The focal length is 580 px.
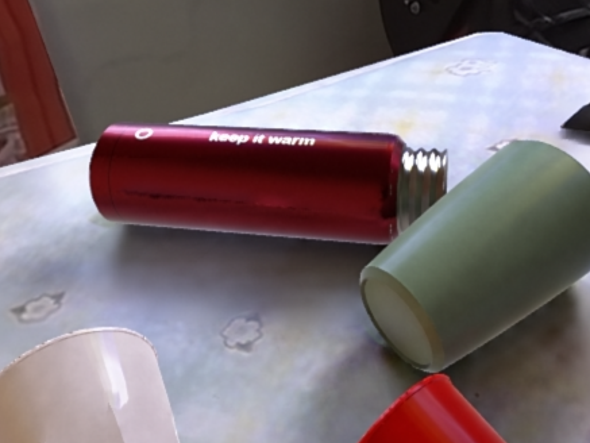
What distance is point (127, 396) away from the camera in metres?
0.207

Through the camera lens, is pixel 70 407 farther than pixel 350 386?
No

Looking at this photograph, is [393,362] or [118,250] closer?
[393,362]

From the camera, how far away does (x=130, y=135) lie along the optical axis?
0.341 metres

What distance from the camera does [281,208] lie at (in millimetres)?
310

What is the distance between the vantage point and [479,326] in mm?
232

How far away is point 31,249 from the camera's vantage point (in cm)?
36.9

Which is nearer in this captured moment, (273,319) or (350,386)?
(350,386)

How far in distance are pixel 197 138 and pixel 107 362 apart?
0.491 feet

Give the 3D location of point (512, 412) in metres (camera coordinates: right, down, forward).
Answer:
(0.089, 0.077, 0.238)

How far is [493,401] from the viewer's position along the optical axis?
24.3 cm

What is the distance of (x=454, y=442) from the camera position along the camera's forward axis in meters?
0.168

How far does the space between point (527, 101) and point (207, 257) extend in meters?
0.285

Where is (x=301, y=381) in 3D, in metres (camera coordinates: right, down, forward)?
(0.004, 0.070, 0.265)

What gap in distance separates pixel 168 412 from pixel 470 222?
137 millimetres

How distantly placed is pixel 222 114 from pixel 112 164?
0.564ft

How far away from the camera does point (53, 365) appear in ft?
0.683
